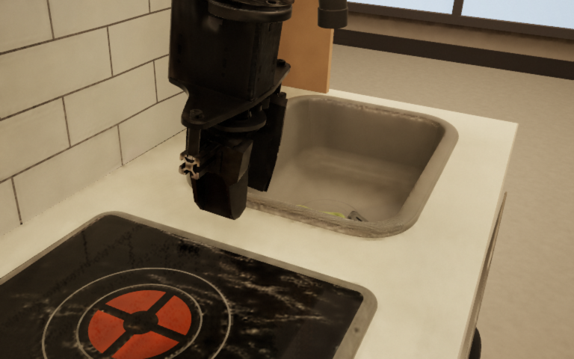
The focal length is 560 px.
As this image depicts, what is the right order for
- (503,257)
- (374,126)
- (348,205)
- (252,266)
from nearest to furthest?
(252,266)
(348,205)
(374,126)
(503,257)

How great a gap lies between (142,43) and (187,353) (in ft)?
0.853

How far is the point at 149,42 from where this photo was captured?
0.438m

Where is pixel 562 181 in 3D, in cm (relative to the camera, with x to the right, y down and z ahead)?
(98.2, 0.7, 197.9)

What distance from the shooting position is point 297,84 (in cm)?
63.1

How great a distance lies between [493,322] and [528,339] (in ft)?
0.263

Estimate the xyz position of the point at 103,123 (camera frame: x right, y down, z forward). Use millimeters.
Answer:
(-136, -42, 411)

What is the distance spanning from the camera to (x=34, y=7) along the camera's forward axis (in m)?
0.332

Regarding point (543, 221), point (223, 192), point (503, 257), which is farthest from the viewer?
point (543, 221)

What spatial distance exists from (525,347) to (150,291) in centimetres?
115.7

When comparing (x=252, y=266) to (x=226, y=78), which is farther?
(x=252, y=266)

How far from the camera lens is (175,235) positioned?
35.1 cm

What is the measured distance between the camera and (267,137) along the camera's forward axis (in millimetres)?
295

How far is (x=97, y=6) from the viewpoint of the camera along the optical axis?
1.242 feet

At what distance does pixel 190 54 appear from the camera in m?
0.260

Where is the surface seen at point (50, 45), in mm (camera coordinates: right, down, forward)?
(-149, -84, 350)

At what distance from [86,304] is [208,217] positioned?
0.110 meters

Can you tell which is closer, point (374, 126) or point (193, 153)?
point (193, 153)

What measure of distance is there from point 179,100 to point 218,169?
0.253m

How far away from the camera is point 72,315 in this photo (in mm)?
282

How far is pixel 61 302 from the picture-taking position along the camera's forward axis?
290 millimetres

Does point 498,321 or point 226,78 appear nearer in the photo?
point 226,78

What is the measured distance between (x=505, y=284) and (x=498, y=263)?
92mm
